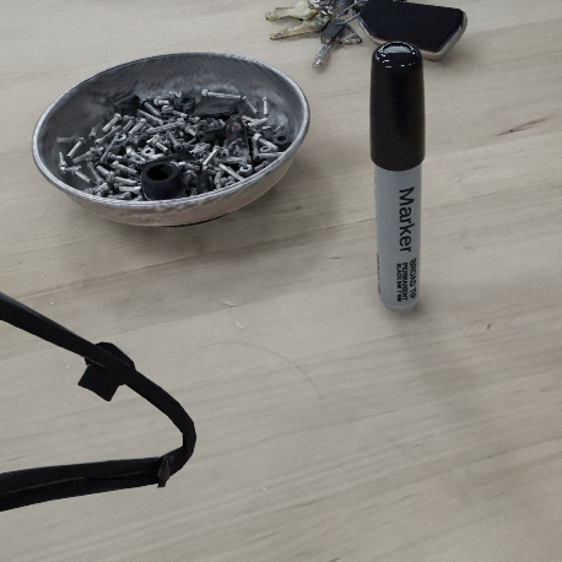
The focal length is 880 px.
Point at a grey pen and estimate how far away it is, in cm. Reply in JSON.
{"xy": [396, 292], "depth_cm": 41.6}
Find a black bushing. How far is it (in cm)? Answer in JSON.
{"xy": [165, 174], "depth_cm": 46.2}
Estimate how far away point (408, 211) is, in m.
0.38
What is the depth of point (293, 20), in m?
0.64
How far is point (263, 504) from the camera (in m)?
0.35
